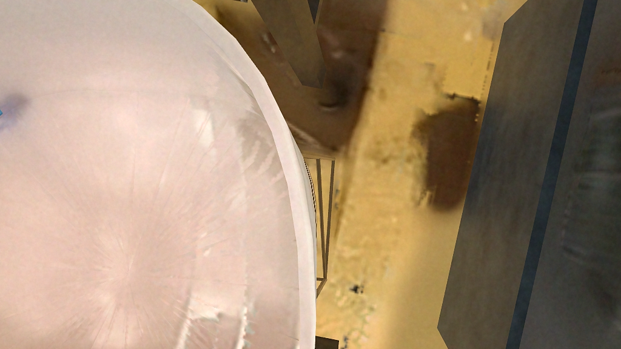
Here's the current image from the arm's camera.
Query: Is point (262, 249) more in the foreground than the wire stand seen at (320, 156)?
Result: Yes
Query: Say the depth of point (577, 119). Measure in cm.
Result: 50.1 cm
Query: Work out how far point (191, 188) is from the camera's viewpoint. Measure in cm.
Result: 32.2 cm
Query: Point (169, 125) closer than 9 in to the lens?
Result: No
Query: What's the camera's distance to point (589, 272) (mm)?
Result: 405 mm
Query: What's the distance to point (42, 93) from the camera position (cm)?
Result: 32.5 cm
